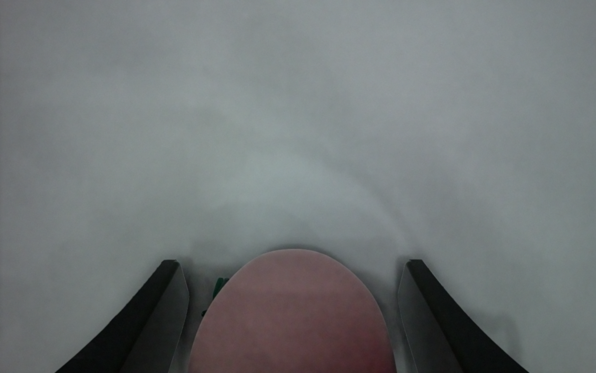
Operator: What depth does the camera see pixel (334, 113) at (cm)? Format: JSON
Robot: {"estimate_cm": 15.4}
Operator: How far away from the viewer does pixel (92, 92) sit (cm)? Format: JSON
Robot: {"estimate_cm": 15.6}
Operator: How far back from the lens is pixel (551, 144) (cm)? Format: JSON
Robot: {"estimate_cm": 15.2}
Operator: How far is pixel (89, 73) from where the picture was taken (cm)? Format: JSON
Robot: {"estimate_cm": 15.8}
